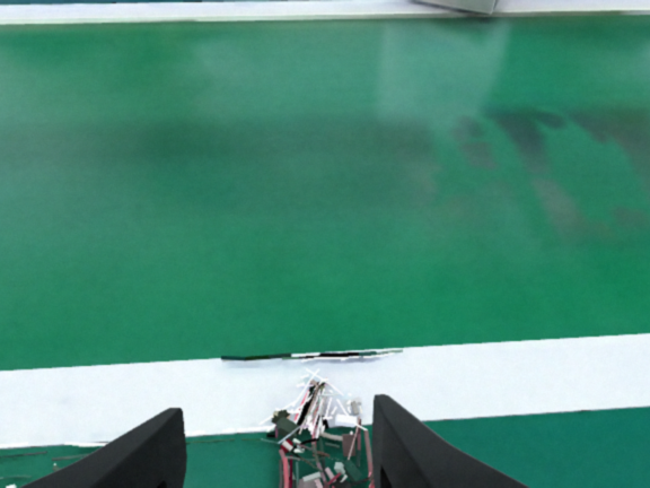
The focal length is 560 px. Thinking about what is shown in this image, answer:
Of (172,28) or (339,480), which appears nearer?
(339,480)

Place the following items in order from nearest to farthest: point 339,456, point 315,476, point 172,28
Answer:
point 315,476
point 339,456
point 172,28

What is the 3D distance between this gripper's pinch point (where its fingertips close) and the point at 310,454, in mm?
143

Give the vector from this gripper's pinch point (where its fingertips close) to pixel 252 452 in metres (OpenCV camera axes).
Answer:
(-0.023, 0.054, 0.133)

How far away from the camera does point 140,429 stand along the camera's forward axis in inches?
3.82

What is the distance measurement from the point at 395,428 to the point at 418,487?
1.7cm

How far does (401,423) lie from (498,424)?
0.623 feet

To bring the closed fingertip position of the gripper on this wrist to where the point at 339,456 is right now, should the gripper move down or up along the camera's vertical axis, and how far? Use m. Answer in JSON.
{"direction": "down", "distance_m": 0.056}

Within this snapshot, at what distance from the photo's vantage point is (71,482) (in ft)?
0.240

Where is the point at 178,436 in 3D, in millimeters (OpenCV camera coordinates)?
(-29, 38, 111)

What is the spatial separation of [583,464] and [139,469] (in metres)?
0.222

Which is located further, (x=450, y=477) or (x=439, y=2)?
(x=439, y=2)

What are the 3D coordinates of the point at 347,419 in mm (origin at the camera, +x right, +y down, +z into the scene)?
(10, 79, 253)

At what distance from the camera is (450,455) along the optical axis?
0.248ft

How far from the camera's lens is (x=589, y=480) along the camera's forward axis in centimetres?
24.3

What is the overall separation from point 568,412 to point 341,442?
0.108 m

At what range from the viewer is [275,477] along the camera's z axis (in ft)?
0.790

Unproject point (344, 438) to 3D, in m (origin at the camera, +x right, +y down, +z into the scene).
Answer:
(0.009, 0.086, 0.248)

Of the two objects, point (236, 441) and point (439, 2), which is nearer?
point (236, 441)

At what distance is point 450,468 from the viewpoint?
7.1cm

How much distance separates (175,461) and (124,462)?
2.8 centimetres

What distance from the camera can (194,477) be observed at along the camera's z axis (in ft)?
0.788

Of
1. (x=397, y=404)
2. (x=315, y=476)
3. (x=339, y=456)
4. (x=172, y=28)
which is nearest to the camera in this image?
(x=397, y=404)

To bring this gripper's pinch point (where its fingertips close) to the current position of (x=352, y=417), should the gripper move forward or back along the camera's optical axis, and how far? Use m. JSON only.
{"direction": "forward", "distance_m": 0.139}

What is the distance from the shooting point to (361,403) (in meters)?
0.263

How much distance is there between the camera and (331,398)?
263 mm

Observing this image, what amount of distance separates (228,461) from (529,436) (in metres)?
0.136
